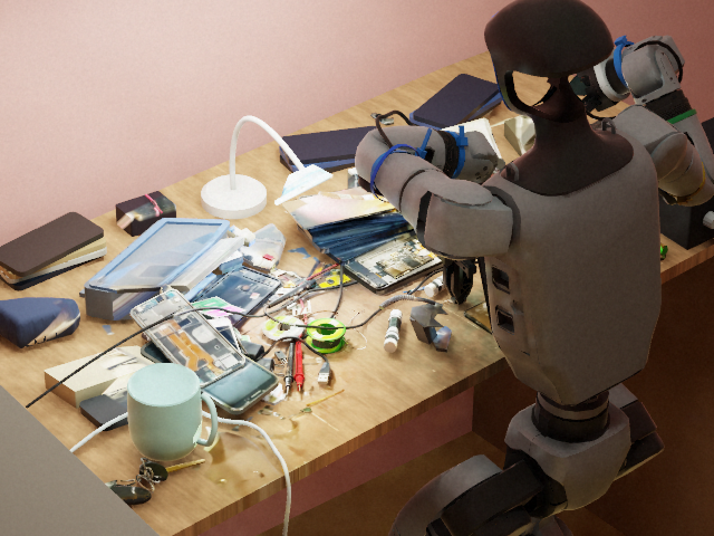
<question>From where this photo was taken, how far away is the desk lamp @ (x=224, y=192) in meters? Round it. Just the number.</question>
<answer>3.1</answer>
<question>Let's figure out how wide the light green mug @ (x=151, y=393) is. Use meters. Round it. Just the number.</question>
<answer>0.1</answer>
